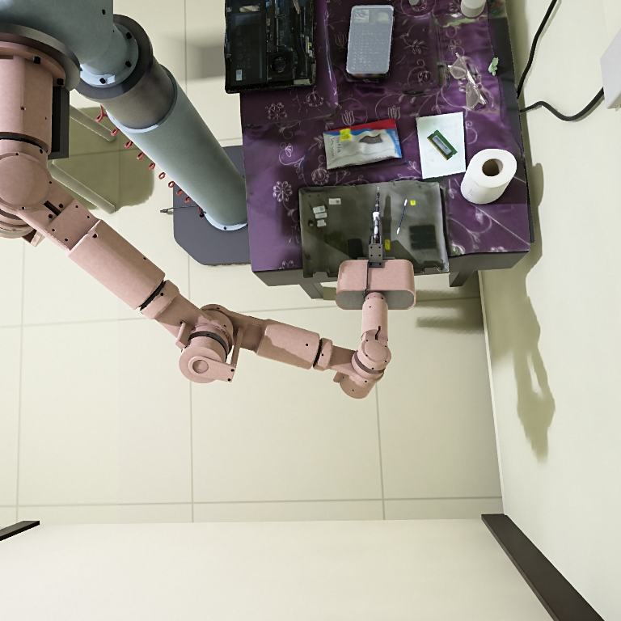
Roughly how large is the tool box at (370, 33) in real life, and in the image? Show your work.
Physical size ~ 17.3 cm
Edges: (366, 82), (373, 5)
Size in pixels = sqrt((373 - 366)**2 + (82 - 5)**2) = 77 px
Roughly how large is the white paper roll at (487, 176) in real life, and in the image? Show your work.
Physical size ~ 12.2 cm
Edges: (474, 202), (501, 149)
Size in pixels = sqrt((501 - 474)**2 + (202 - 149)**2) = 59 px
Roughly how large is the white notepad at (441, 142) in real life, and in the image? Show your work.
Physical size ~ 14.2 cm
Edges: (439, 114), (445, 175)
Size in pixels = sqrt((445 - 439)**2 + (175 - 114)**2) = 61 px
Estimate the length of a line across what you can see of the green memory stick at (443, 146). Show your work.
Physical size ~ 6.9 cm
Edges: (431, 133), (451, 155)
Size in pixels = sqrt((451 - 431)**2 + (155 - 133)**2) = 30 px
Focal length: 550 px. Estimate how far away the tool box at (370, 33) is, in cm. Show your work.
Depth = focal length * physical size / size in pixels = 550 * 17.3 / 77 = 123.6 cm
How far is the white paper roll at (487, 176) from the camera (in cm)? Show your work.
Depth = focal length * physical size / size in pixels = 550 * 12.2 / 59 = 113.7 cm
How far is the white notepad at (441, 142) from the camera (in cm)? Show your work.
Depth = focal length * physical size / size in pixels = 550 * 14.2 / 61 = 128.0 cm
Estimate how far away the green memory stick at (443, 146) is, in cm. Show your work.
Depth = focal length * physical size / size in pixels = 550 * 6.9 / 30 = 126.5 cm
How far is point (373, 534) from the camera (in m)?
1.681
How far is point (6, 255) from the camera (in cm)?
216.1
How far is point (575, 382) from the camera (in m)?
1.050
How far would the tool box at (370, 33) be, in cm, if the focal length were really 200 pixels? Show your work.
Depth = focal length * physical size / size in pixels = 200 * 17.3 / 77 = 44.9 cm
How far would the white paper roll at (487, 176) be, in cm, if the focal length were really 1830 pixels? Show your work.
Depth = focal length * physical size / size in pixels = 1830 * 12.2 / 59 = 378.4 cm
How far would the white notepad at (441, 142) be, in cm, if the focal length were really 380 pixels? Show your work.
Depth = focal length * physical size / size in pixels = 380 * 14.2 / 61 = 88.5 cm
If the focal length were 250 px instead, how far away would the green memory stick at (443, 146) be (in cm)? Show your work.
Depth = focal length * physical size / size in pixels = 250 * 6.9 / 30 = 57.5 cm
